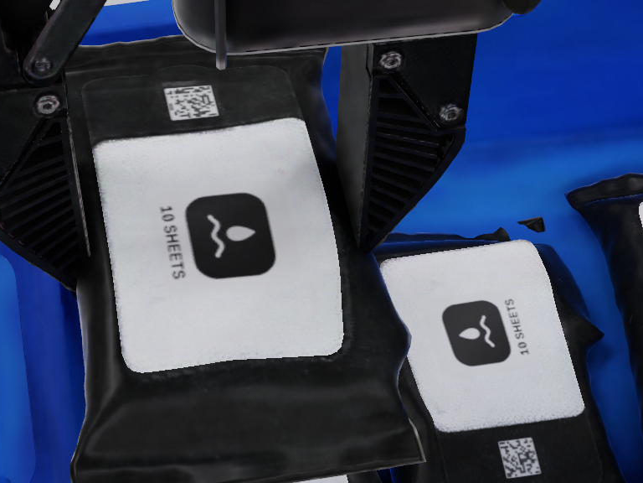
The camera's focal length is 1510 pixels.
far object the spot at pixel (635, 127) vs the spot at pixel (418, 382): The spot at pixel (635, 127)
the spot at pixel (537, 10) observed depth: 0.506m
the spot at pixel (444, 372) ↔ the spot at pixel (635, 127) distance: 0.139m
